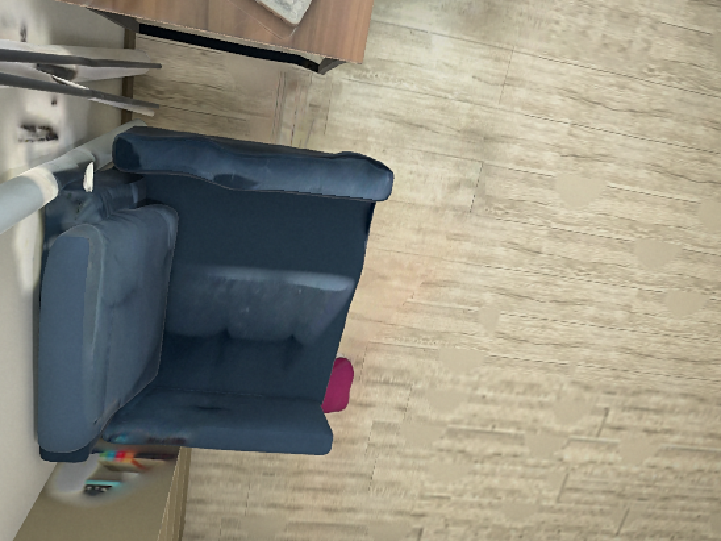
Tell me: pixel (21, 83) or pixel (259, 404), which is nearer the camera?
=> Going with pixel (21, 83).
Depth reading at the blue armchair seen at (230, 307)?
=> It's about 160.4 cm away.
What is the depth value of pixel (94, 282)?
=> It's 111.6 cm away.
I need the actual distance from pixel (94, 282) to the blue armchair seen at (230, 307), not the on-screen one.
=> They're about 52.3 cm apart.
How far does pixel (88, 254) lie from the point of view of this shot?
=> Estimated at 108.5 cm.
Is distance camera to pixel (137, 431) smaller than 70 cm? Answer yes or no.
=> No
Compute the norm of the vector from pixel (21, 83) to pixel (259, 404).
=> Close to 114.4 cm.
From pixel (94, 315), how far is pixel (137, 431)?
=> My estimate is 49.8 cm.
